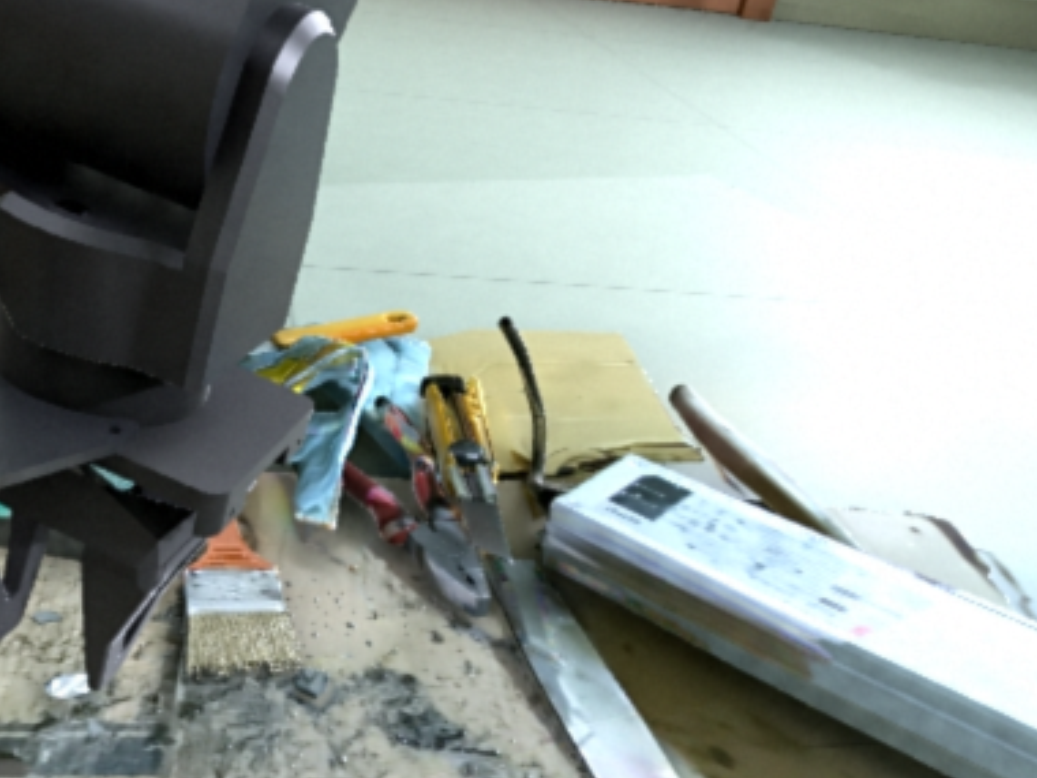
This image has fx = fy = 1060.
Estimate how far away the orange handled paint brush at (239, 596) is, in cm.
42.9
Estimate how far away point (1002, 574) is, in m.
0.551
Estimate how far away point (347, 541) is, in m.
0.489
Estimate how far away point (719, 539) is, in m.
0.447
